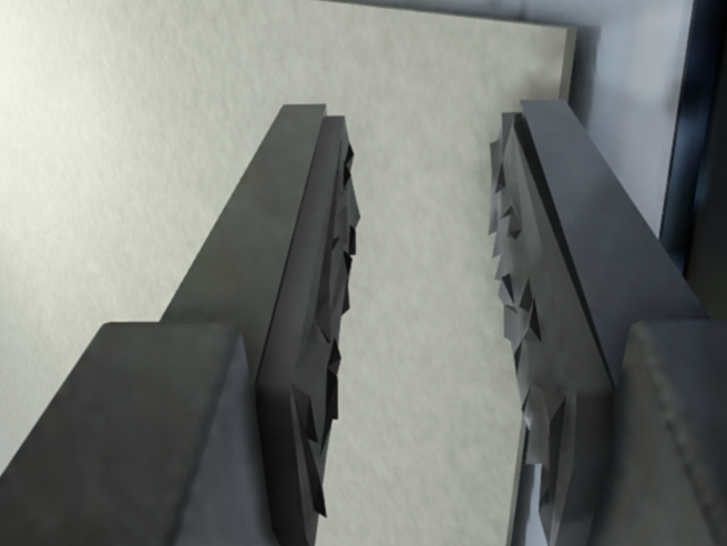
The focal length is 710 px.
How much distance separates the camera from the surface at column 246, row 251, in cm? Use a full sentence.
In this image, the depth of the surface at column 246, row 251 is roughly 5.0 centimetres.
Is the surface at column 286, row 254 in front of the surface at column 453, row 172, as seen from the camera? Reply YES or NO.
YES
Is the separation between the surface at column 19, row 407 and the camera under 70 centimetres? Reply YES or NO.
YES
Roughly how far is the surface at column 453, row 172 from the surface at column 212, row 60 in the actual scene, in cm? Use a full sentence.
From the surface at column 453, row 172 to the surface at column 212, row 60 it is 5.9 centimetres.
Could you estimate how far the surface at column 213, row 14 is from the camera, in cm? Use a full sentence.
In this image, the depth of the surface at column 213, row 14 is roughly 12.9 centimetres.
What's the distance from my viewpoint to the surface at column 212, row 60, in cm? Use a full sentence.
From the lens, the surface at column 212, row 60 is about 13.2 centimetres away.
Give the depth of the surface at column 442, row 528 relative to the camera. I need it in cm. Use a full sentence.
From the lens, the surface at column 442, row 528 is about 12.3 centimetres away.
Compute the norm of the vector from the surface at column 213, row 14 to the surface at column 442, row 528. I need it in cm. Use a full sentence.
The real-world distance between the surface at column 213, row 14 and the surface at column 442, row 528 is approximately 9.9 centimetres.
